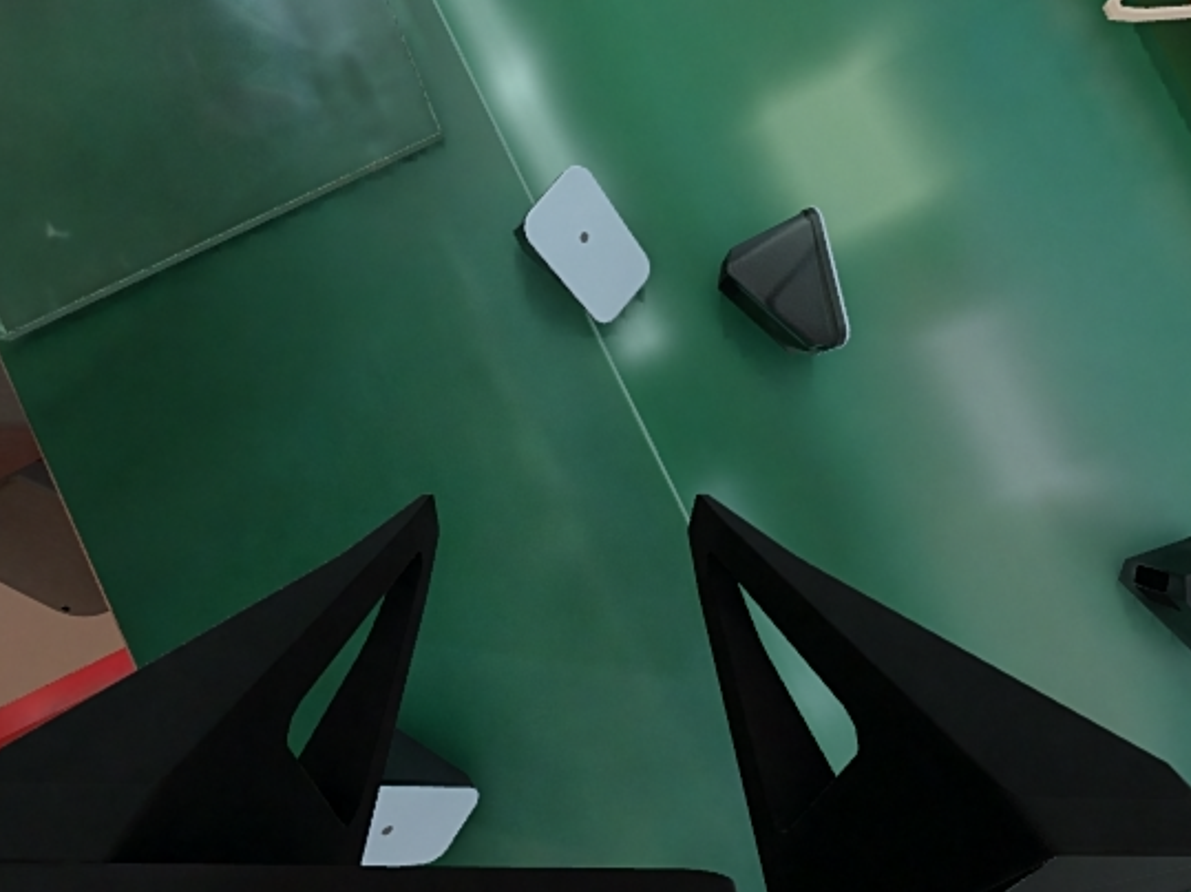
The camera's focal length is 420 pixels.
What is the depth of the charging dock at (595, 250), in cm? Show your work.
Actual size ≈ 7.0 cm
Edges: (541, 198), (637, 291)
Size in pixels = √((637 − 541)² + (291 − 198)²) = 134 px
Distance = focal length × actual size / size in pixels = 420 × 7.0 / 134 = 21.9 cm
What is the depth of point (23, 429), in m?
0.406
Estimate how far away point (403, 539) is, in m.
0.090
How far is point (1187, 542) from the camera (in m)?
0.232
